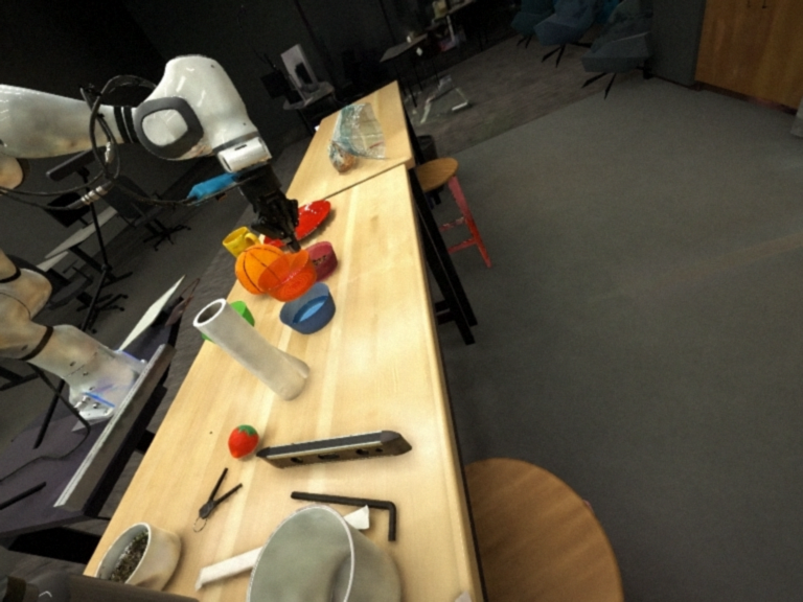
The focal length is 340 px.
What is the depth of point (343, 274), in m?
0.820
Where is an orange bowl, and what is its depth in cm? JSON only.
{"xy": [300, 267], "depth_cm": 73.2}
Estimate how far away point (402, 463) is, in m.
0.430
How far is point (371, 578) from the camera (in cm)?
28.7
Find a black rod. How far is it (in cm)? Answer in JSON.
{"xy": [392, 516], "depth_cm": 38.3}
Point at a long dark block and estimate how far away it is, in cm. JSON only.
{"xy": [339, 445], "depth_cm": 43.6}
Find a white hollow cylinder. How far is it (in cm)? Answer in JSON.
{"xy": [292, 369], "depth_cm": 58.1}
